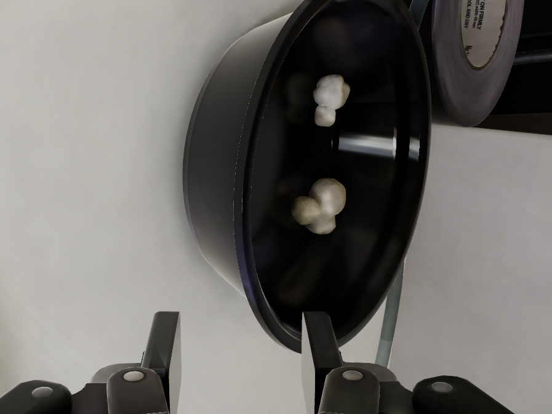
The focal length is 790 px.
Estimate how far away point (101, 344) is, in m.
0.342
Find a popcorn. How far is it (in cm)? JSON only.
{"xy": [330, 199], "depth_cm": 43.5}
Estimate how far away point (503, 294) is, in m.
1.123
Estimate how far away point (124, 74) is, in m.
0.324
